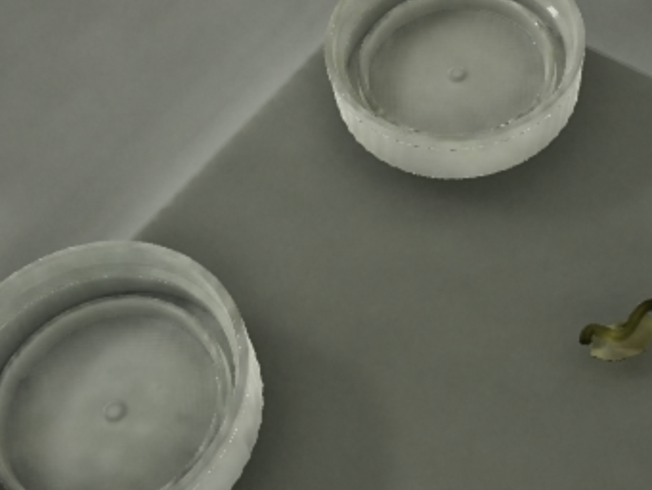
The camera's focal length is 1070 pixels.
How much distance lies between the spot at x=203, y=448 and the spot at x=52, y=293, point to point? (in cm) About 2.6 cm.
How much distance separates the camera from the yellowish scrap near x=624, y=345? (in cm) About 11.4 cm.
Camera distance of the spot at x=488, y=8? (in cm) About 13.9 cm.
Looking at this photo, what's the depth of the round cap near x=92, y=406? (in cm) About 11.9 cm.
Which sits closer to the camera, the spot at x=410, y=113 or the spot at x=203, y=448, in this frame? The spot at x=203, y=448.
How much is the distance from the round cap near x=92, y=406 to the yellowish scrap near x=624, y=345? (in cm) About 5.8 cm.
